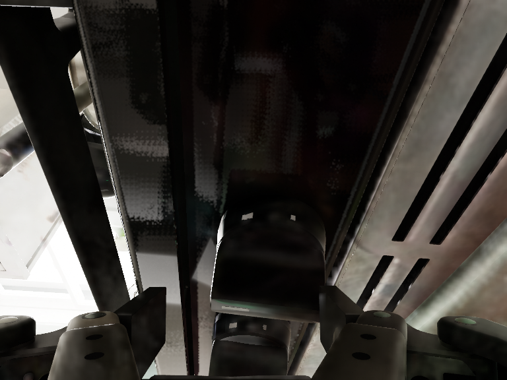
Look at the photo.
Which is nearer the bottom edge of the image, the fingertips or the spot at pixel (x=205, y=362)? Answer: The spot at pixel (x=205, y=362)
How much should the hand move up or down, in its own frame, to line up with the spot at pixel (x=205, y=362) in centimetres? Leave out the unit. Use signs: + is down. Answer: 8.3
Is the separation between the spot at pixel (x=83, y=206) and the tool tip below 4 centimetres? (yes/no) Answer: No
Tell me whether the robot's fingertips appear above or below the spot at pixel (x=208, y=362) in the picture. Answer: Above
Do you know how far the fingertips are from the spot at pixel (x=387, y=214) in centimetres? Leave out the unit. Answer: 7.7
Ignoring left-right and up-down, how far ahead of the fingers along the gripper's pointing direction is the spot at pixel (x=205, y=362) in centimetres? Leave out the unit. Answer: 14.6
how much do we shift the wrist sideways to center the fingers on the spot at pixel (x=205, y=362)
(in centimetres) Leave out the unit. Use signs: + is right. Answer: -3.6
